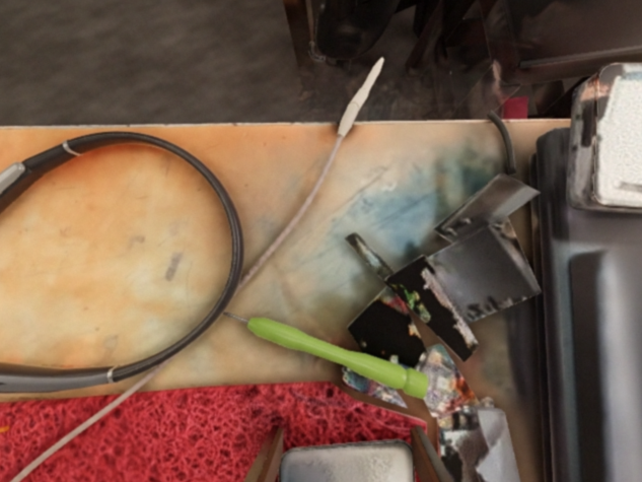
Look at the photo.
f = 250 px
Question: What's the z-distance of the black neckband earphone at (17, 372) from the camera? Round it.
Answer: 17 cm

Question: Which sits in front relative to the camera, the white cable at (148, 375) or the spot at pixel (402, 472)?
Answer: the spot at pixel (402, 472)

Question: What distance is the spot at pixel (208, 389) from the camera at? Round it.
Answer: 17 cm

Question: Tell which is farther away: the spot at pixel (148, 457) or the spot at pixel (382, 446).
Answer: the spot at pixel (148, 457)

Question: Can you tell how far the spot at pixel (454, 295) is from the camera? Round it.
Answer: 15 cm

Question: The green screwdriver at (262, 326) — depth? Round it.
Answer: 16 cm

Question: what is distance of the spot at pixel (231, 438) to the camera
Round it.
Answer: 16 cm

